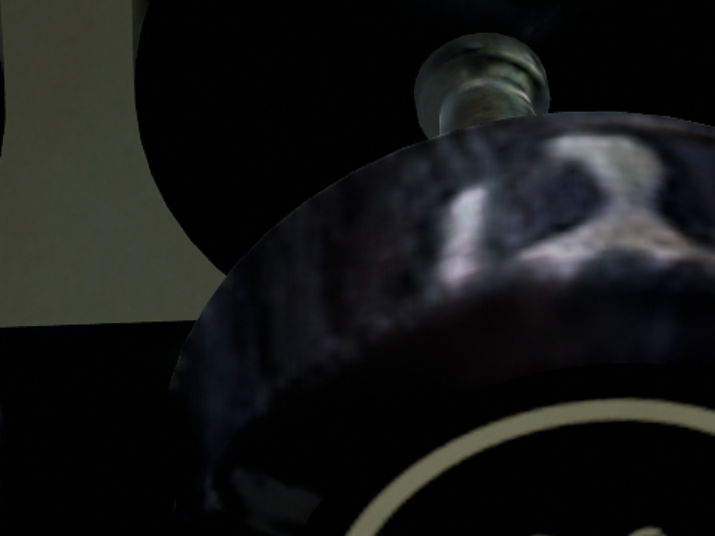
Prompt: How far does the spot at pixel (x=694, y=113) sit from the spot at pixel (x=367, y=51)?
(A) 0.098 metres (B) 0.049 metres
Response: (A) 0.098 metres

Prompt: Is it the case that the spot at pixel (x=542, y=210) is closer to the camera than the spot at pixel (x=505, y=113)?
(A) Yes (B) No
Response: (A) Yes

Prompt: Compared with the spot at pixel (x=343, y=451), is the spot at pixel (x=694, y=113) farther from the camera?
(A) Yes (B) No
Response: (A) Yes

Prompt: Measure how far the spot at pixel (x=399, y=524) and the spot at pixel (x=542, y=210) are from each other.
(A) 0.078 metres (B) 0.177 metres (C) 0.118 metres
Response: (A) 0.078 metres

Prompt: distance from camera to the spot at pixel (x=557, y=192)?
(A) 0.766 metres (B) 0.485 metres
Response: (A) 0.766 metres

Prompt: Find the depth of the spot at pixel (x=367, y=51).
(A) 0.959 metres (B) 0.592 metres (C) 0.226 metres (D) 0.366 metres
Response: (A) 0.959 metres

